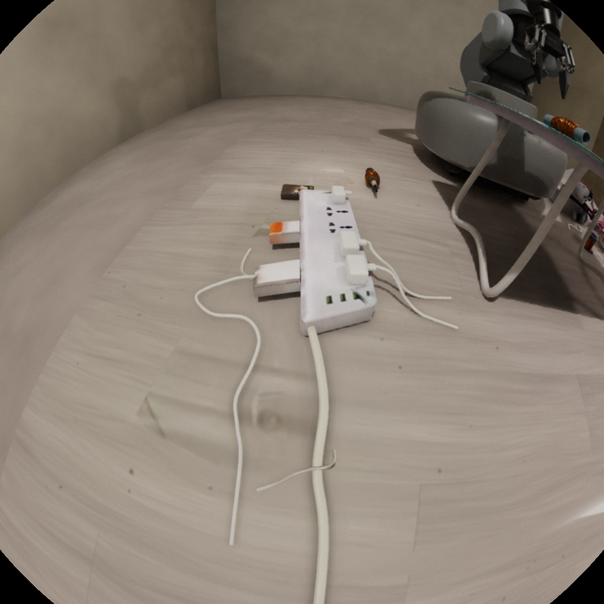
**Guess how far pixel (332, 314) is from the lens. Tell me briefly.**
Around 326 millimeters.

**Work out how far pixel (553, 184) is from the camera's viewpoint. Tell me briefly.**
About 532 millimeters from the camera.

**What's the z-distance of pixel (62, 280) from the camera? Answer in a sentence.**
Pixel (62, 280) sits about 415 millimeters away.

